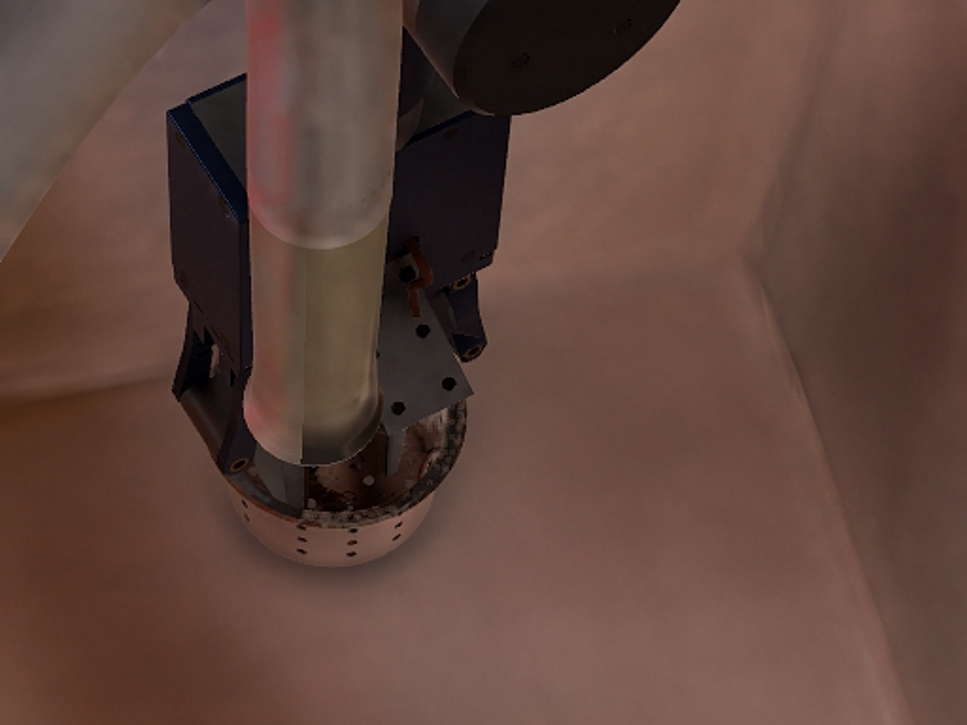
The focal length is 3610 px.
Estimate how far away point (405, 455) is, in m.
1.115
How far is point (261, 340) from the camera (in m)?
0.518
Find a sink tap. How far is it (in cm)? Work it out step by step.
Pixel: (308, 403)
Endpoints: (249, 232), (387, 233)
Apparent size = √((387 - 249)² + (233 - 232)²) = 138 px
Physical size ≈ 1.9 cm
Depth = focal length × physical size / apparent size = 3610 × 1.9 / 138 = 49.7 cm
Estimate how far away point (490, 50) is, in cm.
75.8
